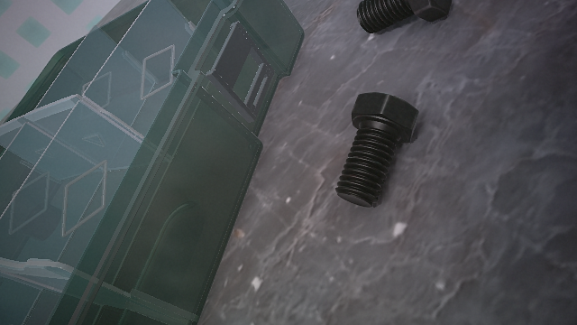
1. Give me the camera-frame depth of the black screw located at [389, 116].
Looks like 0.128 m.
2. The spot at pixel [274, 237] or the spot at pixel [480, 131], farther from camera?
That would be the spot at pixel [274, 237].
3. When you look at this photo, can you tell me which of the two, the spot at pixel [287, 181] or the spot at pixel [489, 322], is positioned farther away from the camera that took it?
It's the spot at pixel [287, 181].
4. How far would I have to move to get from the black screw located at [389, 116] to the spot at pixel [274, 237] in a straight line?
I get 0.060 m.
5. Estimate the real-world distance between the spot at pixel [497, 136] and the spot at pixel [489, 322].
I get 0.052 m.
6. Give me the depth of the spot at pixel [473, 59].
Depth: 0.144 m.
